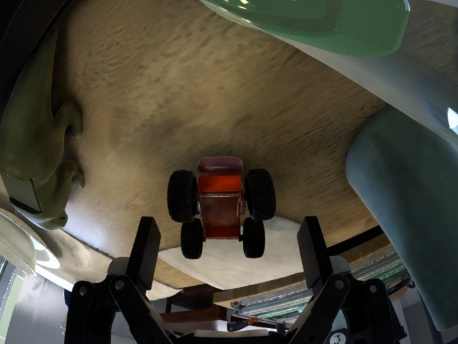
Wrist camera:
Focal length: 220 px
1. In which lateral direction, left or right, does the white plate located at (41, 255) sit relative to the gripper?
left
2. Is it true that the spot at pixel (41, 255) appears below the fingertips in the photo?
yes
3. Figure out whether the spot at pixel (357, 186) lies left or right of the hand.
right
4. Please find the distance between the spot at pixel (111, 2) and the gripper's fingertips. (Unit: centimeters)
13.7
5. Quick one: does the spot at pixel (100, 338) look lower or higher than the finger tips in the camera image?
lower
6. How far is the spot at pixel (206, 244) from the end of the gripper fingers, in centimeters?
8.9
